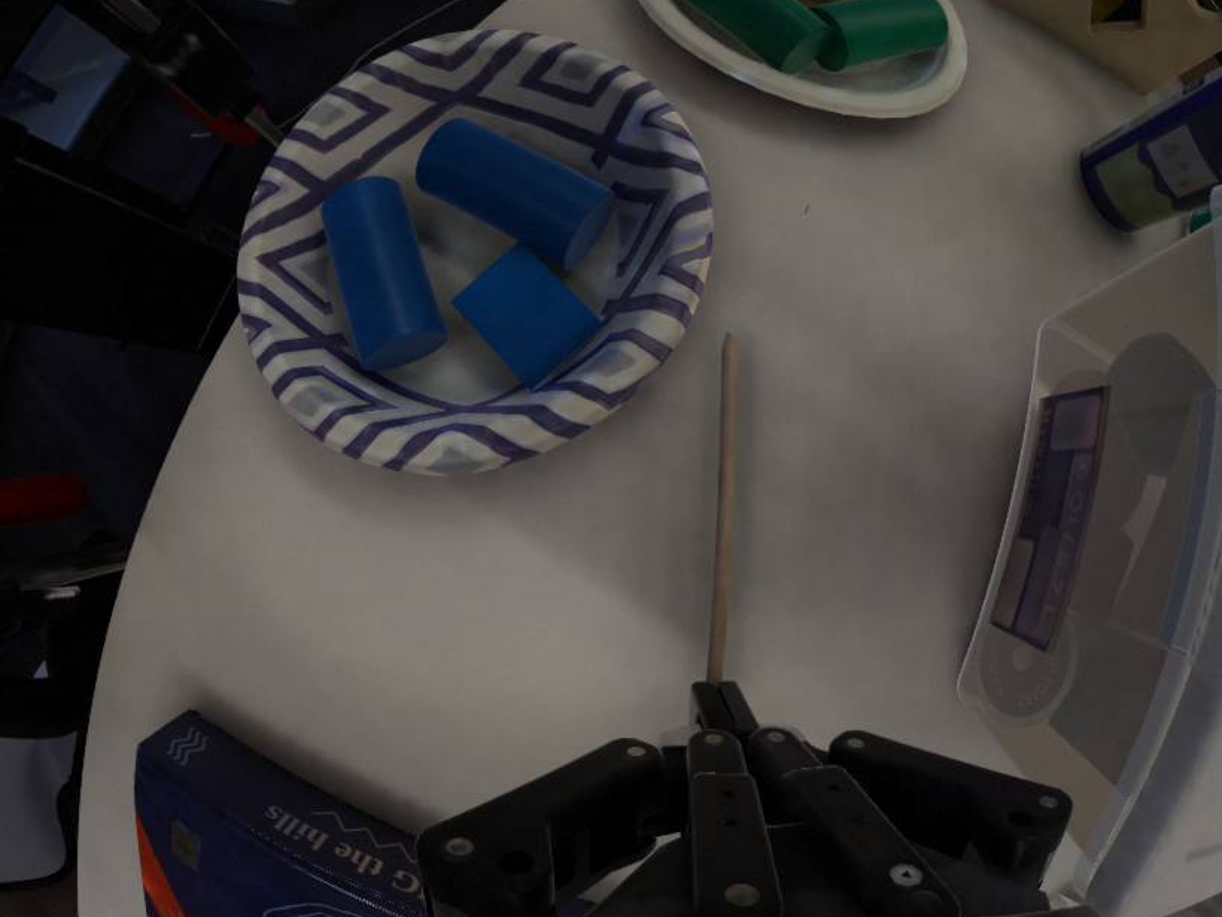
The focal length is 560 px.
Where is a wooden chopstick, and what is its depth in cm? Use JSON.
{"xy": [722, 574], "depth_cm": 15.5}
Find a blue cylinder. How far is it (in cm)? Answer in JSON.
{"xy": [561, 210], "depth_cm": 14.3}
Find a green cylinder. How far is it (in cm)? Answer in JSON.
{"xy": [896, 20], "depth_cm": 13.1}
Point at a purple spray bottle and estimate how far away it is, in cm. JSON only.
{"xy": [1128, 196], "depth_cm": 14.0}
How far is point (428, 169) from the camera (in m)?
0.145
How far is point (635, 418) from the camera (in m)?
0.181
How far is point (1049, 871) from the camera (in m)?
0.205
